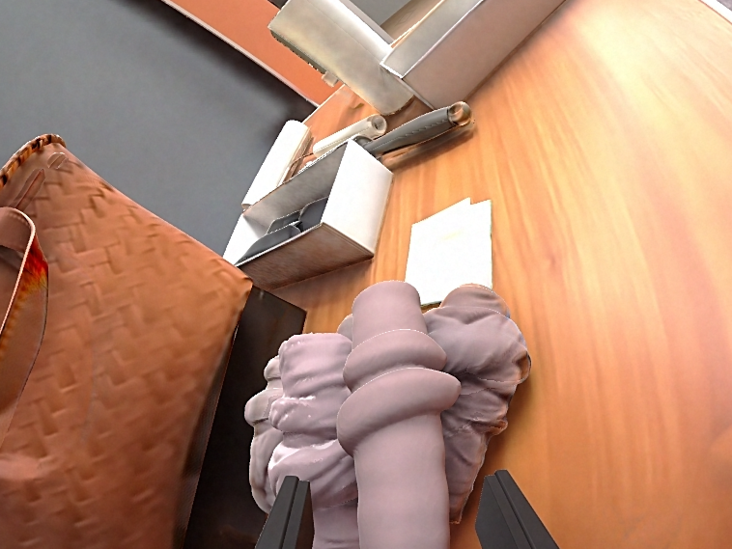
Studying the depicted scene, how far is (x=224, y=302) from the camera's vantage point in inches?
9.19

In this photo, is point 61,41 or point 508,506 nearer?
point 508,506

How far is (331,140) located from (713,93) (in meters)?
0.398

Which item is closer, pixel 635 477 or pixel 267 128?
pixel 635 477

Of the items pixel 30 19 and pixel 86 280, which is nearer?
pixel 86 280

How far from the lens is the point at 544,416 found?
0.150 metres

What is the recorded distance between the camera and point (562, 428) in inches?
5.53

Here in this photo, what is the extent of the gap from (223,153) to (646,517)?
0.965 meters

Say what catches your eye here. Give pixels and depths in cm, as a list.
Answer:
- tall white holder (328, 48): 33.5 cm
- rolled mauve-grey cloth (417, 517): 10.1 cm
- brown woven basket (74, 334): 15.4 cm
- long grey box (513, 11): 26.0 cm

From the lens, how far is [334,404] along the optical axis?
0.153 metres

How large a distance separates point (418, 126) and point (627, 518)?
298mm

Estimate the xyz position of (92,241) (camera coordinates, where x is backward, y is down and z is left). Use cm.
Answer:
(-17.8, -1.8, 15.5)

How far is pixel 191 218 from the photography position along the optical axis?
75.0 centimetres

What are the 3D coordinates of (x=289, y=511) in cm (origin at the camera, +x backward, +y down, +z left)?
(-8.1, 5.9, 1.9)

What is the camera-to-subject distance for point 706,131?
0.130m

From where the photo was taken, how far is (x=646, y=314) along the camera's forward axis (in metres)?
0.132

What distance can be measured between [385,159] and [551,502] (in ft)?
1.068

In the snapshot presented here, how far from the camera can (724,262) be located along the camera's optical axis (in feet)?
0.360
